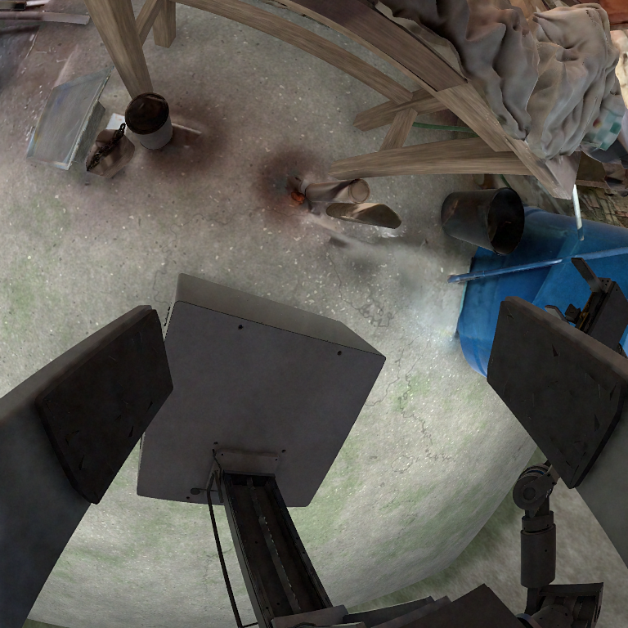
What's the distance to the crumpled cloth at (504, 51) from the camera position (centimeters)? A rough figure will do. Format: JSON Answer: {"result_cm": 19}
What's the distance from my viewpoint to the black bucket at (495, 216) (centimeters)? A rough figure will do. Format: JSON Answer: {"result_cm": 110}
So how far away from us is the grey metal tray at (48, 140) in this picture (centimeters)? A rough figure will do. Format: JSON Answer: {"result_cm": 53}
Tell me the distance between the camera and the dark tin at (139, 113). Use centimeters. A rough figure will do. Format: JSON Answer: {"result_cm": 53}
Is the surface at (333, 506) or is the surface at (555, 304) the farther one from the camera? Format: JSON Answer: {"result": "surface at (333, 506)"}
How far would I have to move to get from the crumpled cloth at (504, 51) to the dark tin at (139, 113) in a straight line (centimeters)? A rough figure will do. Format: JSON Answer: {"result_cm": 67}
